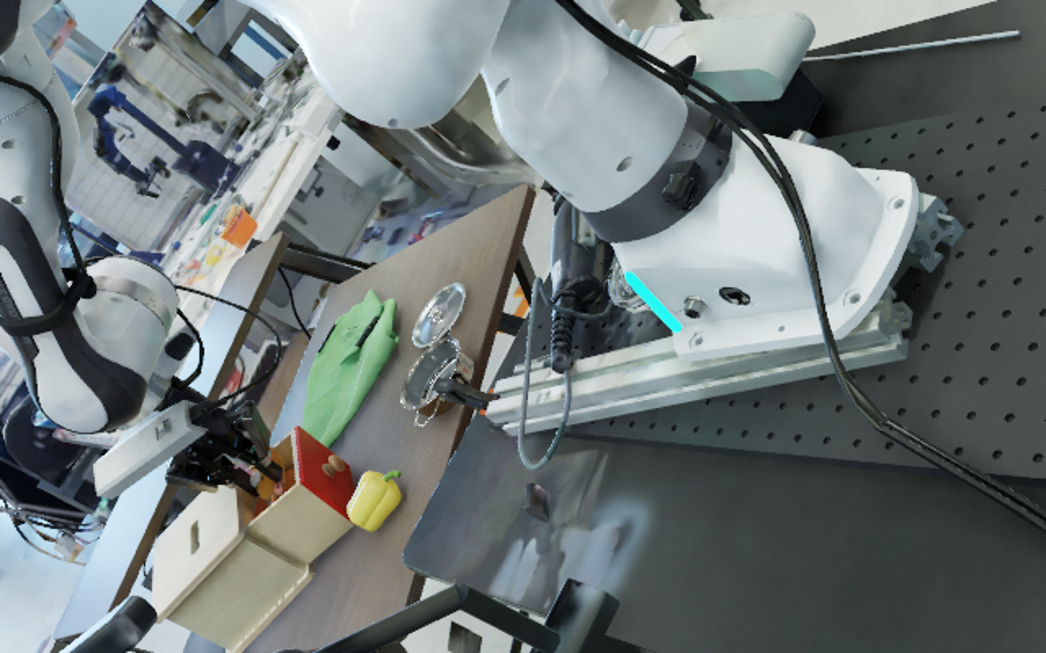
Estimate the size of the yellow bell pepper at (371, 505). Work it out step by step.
Actual size ≈ 6.7 cm
Edges: (361, 527), (389, 472)
Size in the image = √((389 - 361)² + (527 - 472)²) = 62 px
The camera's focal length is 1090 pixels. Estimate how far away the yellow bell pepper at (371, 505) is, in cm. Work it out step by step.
Distance = focal length · actual size / size in the image = 1090 · 6.7 / 62 = 117.8 cm
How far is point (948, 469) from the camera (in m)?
0.626
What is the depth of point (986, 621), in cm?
60.8
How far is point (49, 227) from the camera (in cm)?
89.7
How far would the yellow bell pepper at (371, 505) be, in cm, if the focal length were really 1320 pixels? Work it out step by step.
Distance = focal length · actual size / size in the image = 1320 · 6.7 / 62 = 142.6 cm
